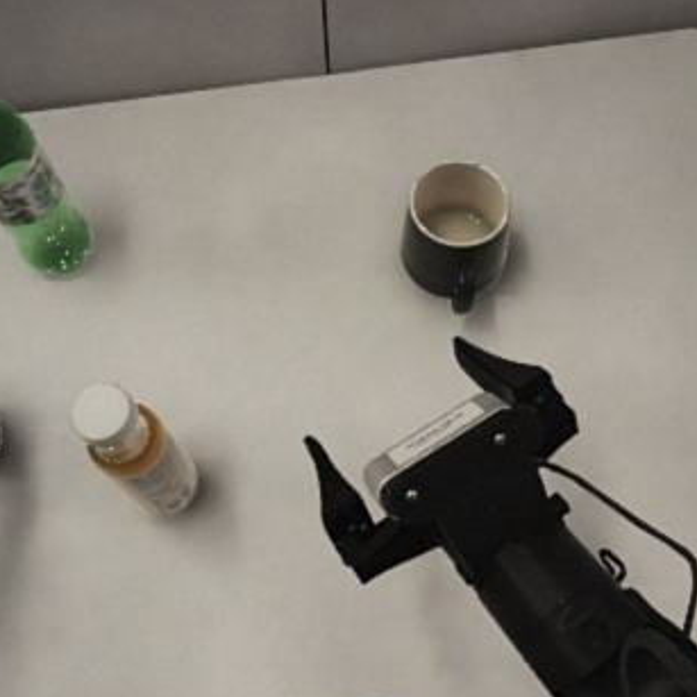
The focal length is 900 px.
The true width of the mug is 8.6 centimetres.
The camera is separated from the orange juice bottle at (169, 480) by 64.7 centimetres.
Checking the mug against the green soda bottle at (42, 207), the farther from the camera turns out to be the mug.
